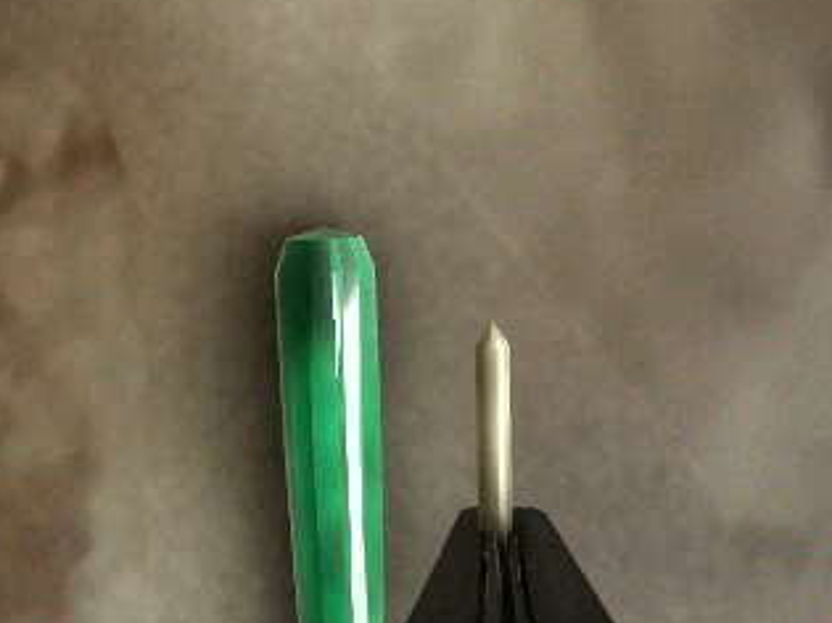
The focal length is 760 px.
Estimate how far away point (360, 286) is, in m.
0.137
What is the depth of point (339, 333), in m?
0.135
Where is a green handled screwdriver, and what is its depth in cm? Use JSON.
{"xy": [349, 431], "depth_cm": 13.7}
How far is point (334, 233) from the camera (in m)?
0.139
